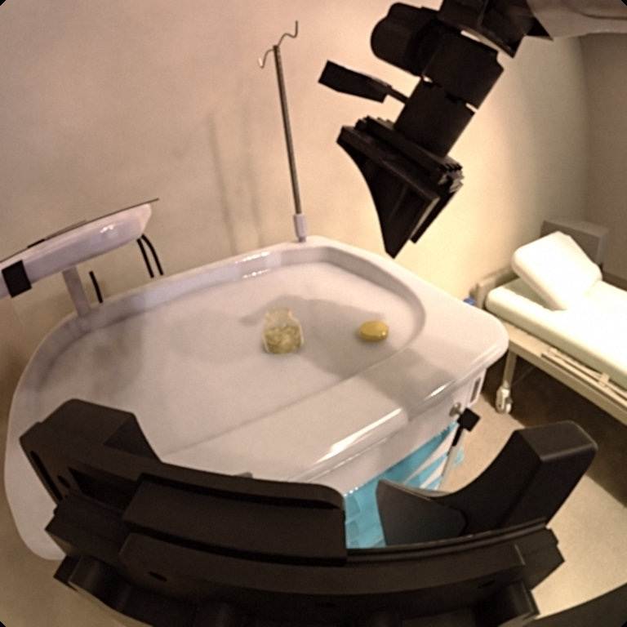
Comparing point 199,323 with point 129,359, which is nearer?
point 129,359

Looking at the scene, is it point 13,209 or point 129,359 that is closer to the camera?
point 129,359

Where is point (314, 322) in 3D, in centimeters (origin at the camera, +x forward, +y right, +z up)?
(41.5, 0.2, -1.3)

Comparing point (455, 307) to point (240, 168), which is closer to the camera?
point (455, 307)

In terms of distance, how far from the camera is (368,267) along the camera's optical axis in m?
0.509

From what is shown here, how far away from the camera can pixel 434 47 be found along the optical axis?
0.177 m

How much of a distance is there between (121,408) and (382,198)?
35.7cm

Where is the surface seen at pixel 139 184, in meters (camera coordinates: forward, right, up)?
(0.564, -0.395, 0.293)

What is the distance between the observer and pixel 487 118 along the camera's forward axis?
3.412 ft

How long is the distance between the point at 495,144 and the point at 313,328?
141.4 cm

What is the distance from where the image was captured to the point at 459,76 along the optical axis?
0.161 m

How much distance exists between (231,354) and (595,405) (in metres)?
1.859

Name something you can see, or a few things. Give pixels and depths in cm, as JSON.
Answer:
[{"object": "bottle", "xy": [281, 333], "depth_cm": 34.2}]

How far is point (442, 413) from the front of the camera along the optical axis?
32.7 centimetres

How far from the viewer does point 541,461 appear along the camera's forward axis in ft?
0.126

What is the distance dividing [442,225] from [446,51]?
105.1cm

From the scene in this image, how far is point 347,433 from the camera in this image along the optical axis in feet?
0.744

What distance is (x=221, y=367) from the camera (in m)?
0.346
